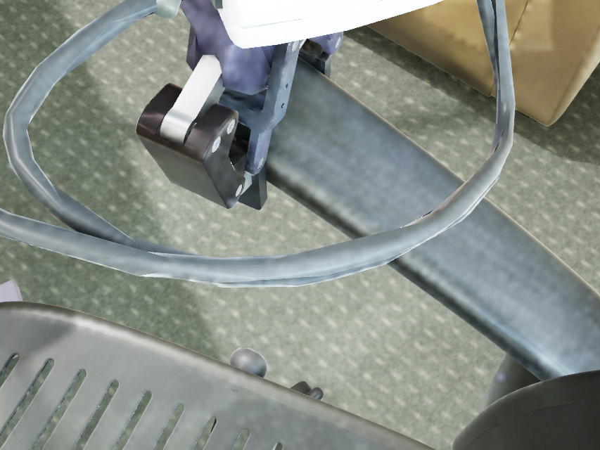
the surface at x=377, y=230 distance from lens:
36.3 centimeters
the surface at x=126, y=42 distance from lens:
133.6 centimeters
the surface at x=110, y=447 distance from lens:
61.5 centimeters
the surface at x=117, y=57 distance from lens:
132.3 centimeters
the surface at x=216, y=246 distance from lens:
118.7 centimeters
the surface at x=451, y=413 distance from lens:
109.2 centimeters
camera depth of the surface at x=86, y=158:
124.3 centimeters
